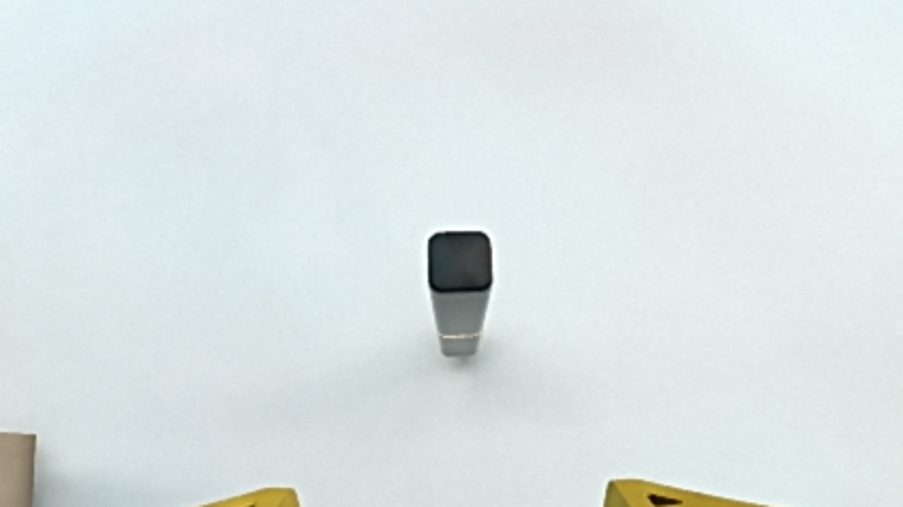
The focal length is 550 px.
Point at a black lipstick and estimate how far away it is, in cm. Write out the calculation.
Position in the image: (473, 279)
Edge pixels: (428, 283), (493, 283)
Size in the image = 493 - 428 = 65 px
Real size ≈ 1.4 cm
Depth = focal length * real size / size in the image = 550 * 1.4 / 65 = 11.8 cm
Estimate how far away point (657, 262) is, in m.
0.23
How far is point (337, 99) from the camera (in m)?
0.25
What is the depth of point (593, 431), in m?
0.20
